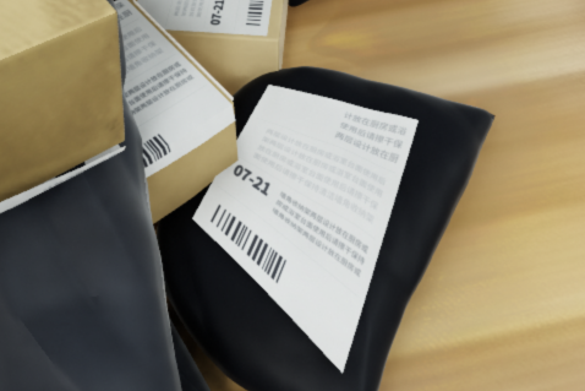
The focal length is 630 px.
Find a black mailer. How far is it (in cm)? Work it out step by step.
Position in the image: (378, 163)
Edge pixels: (238, 385), (363, 78)
Apparent size = sqrt((363 - 238)^2 + (385 - 78)^2) = 331 px
Actual size: about 21.0 cm
Depth = focal length * actual size / apparent size = 630 * 21.0 / 331 = 40.0 cm
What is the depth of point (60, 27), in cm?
20.9
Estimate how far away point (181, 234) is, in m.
0.37
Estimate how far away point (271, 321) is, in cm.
34.1
